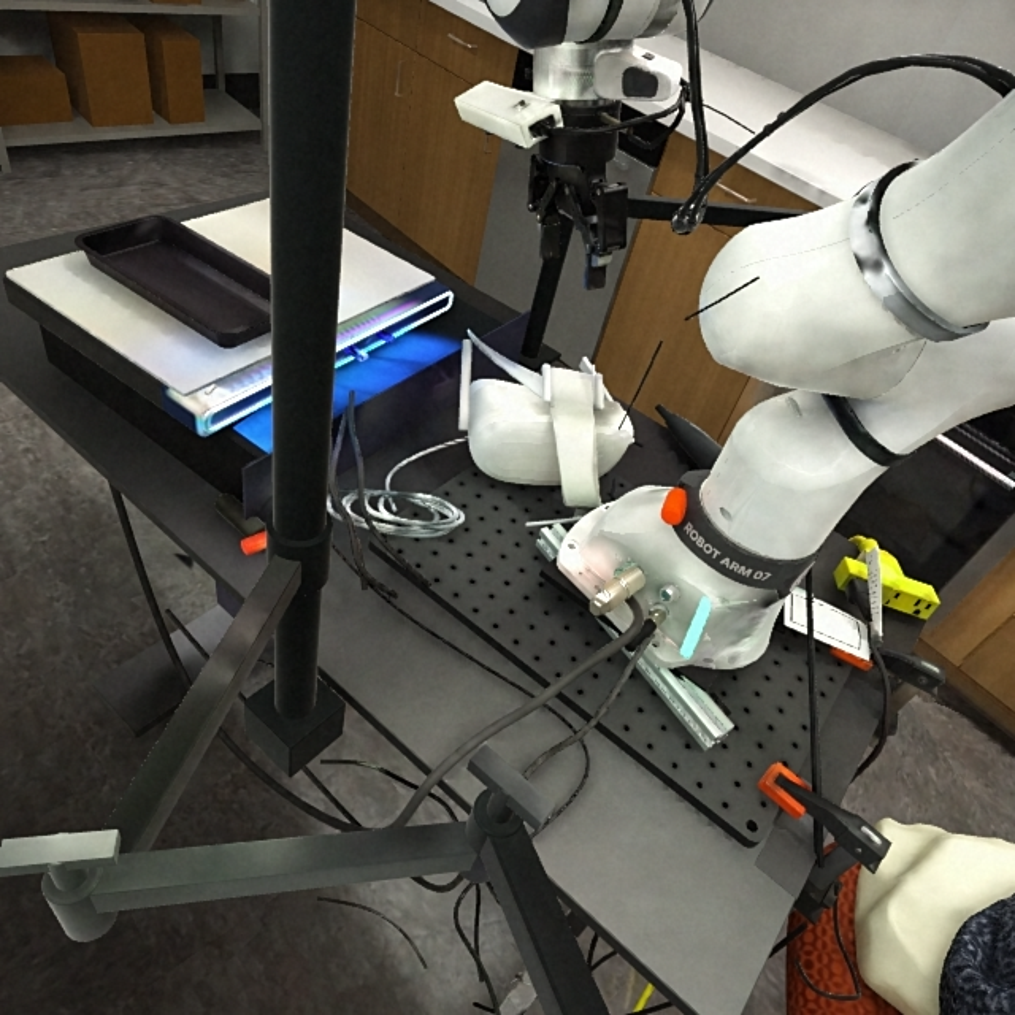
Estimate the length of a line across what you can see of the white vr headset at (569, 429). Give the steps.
Physical size ~ 19.9 cm
Edges: (460, 404), (630, 444)
Size in the image = sqrt((630 - 460)**2 + (444 - 404)**2) = 175 px
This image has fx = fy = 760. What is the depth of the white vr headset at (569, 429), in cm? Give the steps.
Depth = focal length * physical size / size in the image = 760 * 19.9 / 175 = 86.4 cm
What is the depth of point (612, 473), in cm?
93.0
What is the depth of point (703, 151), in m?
0.561
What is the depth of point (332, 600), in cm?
72.4
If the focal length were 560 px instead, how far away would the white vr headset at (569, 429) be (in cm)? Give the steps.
Depth = focal length * physical size / size in the image = 560 * 19.9 / 175 = 63.7 cm
